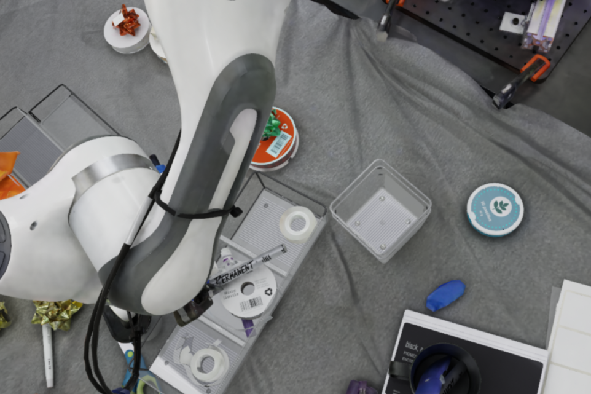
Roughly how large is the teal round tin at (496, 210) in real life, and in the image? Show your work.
True size ≈ 7.7 cm
Edge pixels: (467, 210), (523, 210)
Size in the image = 523 - 467 = 56 px
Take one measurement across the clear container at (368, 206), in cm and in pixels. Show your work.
True size ≈ 10.3 cm
Edge pixels: (354, 180), (408, 232)
Size in the image = sqrt((408 - 354)^2 + (232 - 180)^2) = 75 px
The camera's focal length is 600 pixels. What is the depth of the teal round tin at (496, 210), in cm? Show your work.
Distance = focal length * true size / size in the image = 600 * 7.7 / 56 = 82.5 cm
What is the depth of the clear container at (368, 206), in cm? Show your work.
Distance = focal length * true size / size in the image = 600 * 10.3 / 75 = 82.4 cm
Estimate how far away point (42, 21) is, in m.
1.10
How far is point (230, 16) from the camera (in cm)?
42.1
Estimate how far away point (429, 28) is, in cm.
97.7
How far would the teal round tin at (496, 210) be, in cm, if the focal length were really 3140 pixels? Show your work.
Distance = focal length * true size / size in the image = 3140 * 7.7 / 56 = 431.8 cm
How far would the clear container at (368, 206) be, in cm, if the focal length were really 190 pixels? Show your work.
Distance = focal length * true size / size in the image = 190 * 10.3 / 75 = 26.1 cm
